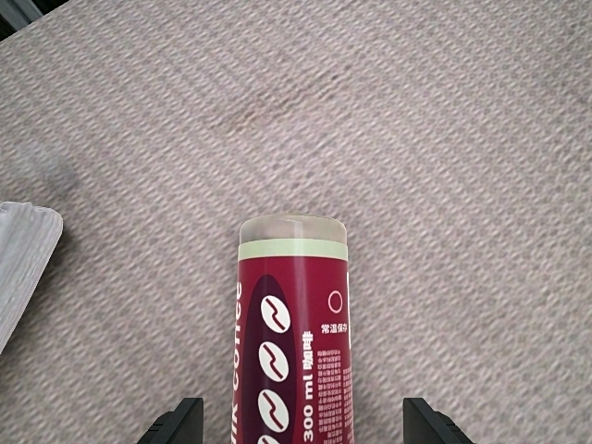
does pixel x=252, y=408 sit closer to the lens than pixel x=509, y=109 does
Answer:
Yep
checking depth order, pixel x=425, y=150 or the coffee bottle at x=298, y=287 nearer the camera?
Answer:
The coffee bottle at x=298, y=287
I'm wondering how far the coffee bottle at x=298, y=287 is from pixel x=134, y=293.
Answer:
10.5 cm
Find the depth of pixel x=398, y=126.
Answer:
22.3 cm
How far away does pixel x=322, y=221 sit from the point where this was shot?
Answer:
15.8 cm
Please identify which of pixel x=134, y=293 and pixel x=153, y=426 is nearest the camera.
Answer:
Pixel x=153, y=426
